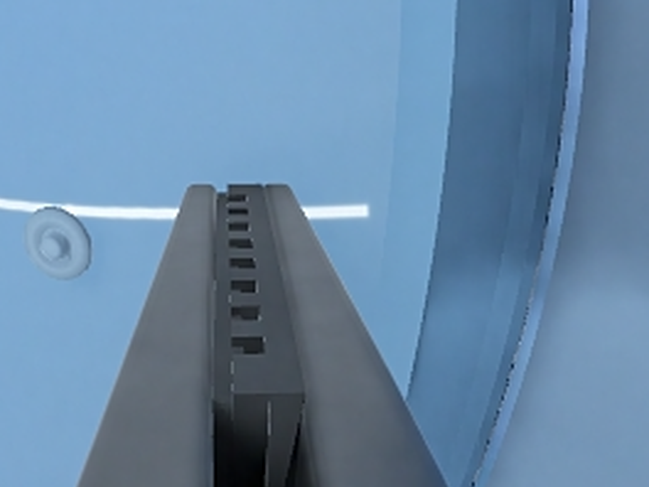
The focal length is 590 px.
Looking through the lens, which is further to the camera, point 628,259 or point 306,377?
point 628,259

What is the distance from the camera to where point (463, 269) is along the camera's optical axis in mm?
73

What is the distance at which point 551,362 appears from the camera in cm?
7.4

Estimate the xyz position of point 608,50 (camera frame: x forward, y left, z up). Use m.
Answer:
(0.058, -0.032, 0.020)

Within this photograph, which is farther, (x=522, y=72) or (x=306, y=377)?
(x=522, y=72)

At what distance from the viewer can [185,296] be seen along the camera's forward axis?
0.138 feet

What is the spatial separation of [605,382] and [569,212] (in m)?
0.025

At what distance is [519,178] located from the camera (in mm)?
67

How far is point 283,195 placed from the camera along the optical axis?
6.4cm

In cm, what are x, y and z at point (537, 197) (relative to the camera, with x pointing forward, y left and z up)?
(6.9, -2.6, 0.5)

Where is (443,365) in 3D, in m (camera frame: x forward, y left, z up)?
(0.078, -0.016, -0.017)

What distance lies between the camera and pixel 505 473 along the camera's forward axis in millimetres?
81

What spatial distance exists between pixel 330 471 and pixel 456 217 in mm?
48

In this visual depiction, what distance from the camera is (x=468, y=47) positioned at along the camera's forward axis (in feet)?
0.206

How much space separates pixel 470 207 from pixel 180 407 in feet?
0.158

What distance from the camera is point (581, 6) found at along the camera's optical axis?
0.174 feet

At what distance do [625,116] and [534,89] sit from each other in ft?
0.037

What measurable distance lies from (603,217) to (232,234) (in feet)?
0.144

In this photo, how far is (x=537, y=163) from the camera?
0.066m

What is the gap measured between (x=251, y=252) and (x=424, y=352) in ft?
0.122

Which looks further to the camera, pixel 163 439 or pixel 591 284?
pixel 591 284
